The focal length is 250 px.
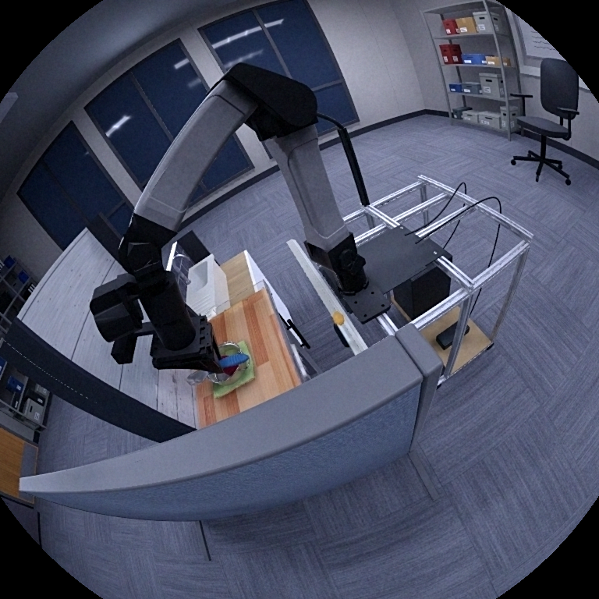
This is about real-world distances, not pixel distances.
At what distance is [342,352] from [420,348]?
3.235ft

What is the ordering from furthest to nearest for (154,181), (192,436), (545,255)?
(545,255), (154,181), (192,436)

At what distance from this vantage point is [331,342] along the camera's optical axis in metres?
1.18

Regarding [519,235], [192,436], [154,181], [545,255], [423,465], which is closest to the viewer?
[192,436]

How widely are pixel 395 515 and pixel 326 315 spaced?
99.9 centimetres

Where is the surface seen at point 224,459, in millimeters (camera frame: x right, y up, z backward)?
(-58, -125, -158)

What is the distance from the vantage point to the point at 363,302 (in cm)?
47.8

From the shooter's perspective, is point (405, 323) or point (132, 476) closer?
point (132, 476)

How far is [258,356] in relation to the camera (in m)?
0.52

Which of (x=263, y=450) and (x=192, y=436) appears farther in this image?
(x=192, y=436)

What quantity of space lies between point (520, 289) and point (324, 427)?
4.311 feet

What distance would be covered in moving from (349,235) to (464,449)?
0.86m

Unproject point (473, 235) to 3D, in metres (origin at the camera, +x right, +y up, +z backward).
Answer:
(1.061, 0.392, -1.208)

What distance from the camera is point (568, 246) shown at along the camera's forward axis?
82.9 cm

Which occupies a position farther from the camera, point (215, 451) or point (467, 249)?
point (467, 249)

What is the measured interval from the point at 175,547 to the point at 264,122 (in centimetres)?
165.0

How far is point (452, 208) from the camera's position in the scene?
1419 millimetres

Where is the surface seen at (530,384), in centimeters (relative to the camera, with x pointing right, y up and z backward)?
(92.4, -33.8, -63.5)

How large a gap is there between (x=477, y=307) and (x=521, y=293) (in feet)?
0.91

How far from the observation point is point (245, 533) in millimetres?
693

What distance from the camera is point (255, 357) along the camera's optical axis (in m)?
0.52

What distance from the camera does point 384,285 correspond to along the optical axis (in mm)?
496

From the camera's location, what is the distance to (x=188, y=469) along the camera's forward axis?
6.31 inches
